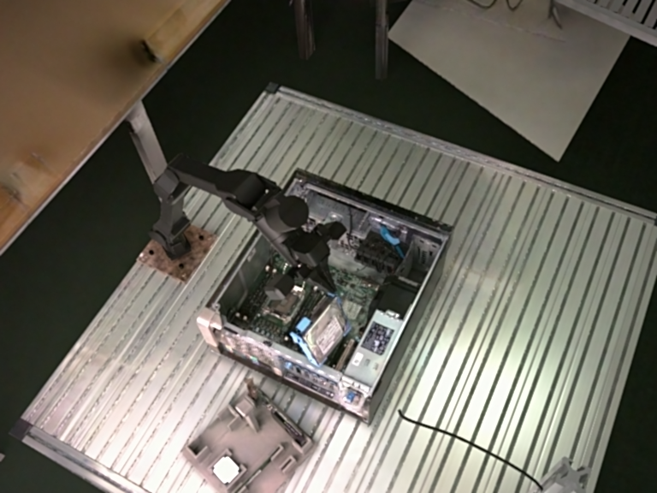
Can you tell how far the silver cpu chip at (x=227, y=475) is from the camera?
I'd say 4.6 feet.

Can you tell how far the spot at (x=174, y=442) is from the camera?
I'd say 4.8 feet.

Can you tell how far the silver hard drive at (x=322, y=335) is from the camera?
I'd say 4.2 feet.

